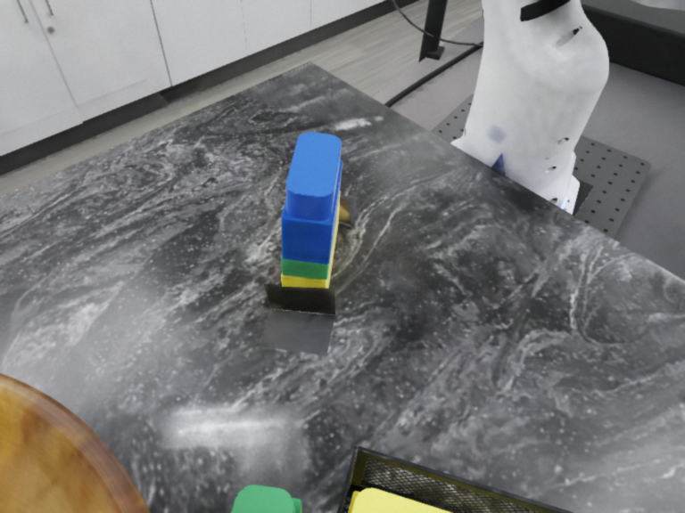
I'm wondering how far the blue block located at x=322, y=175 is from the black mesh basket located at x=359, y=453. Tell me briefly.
About 0.155 m, straight-line.
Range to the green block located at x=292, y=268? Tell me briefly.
Close to 0.332 m.
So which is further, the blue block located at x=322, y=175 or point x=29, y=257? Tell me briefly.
point x=29, y=257
